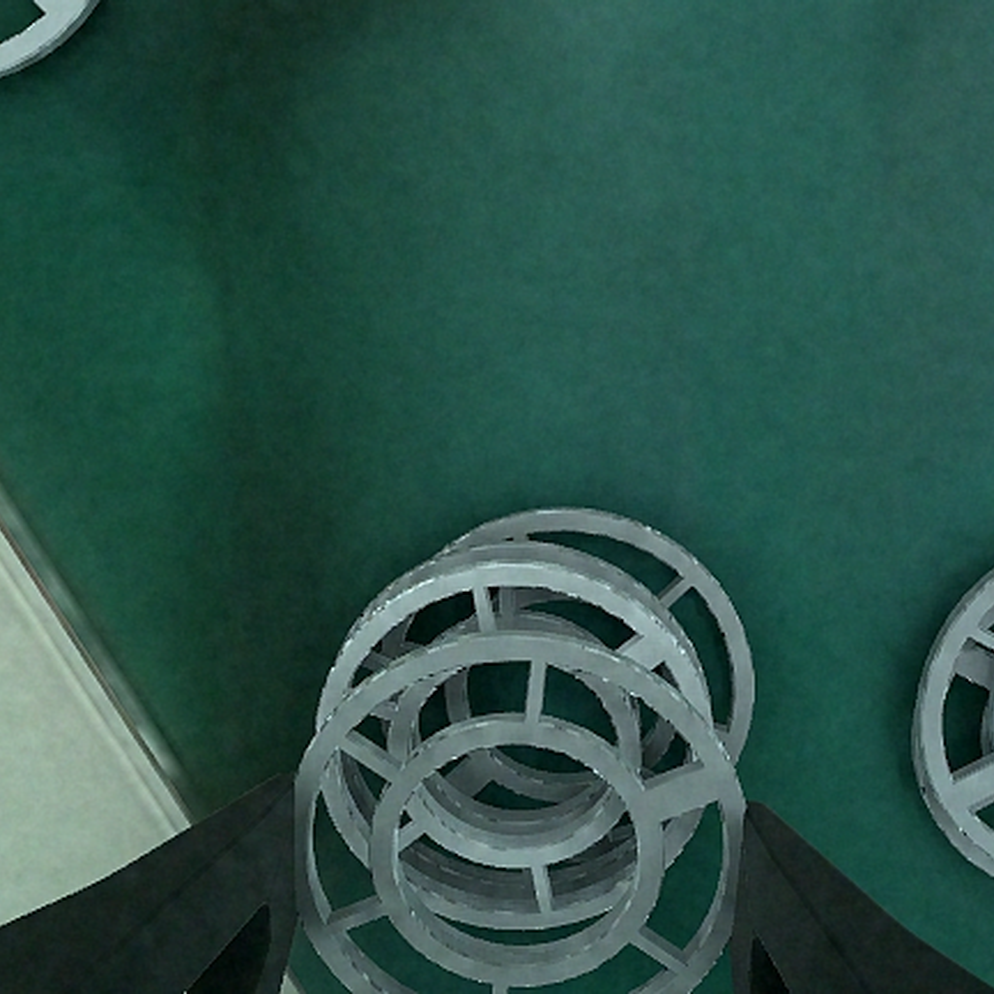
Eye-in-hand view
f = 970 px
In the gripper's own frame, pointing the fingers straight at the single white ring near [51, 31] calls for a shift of 5.8 cm left and 8.8 cm up.
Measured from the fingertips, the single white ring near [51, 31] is 11.1 cm away.
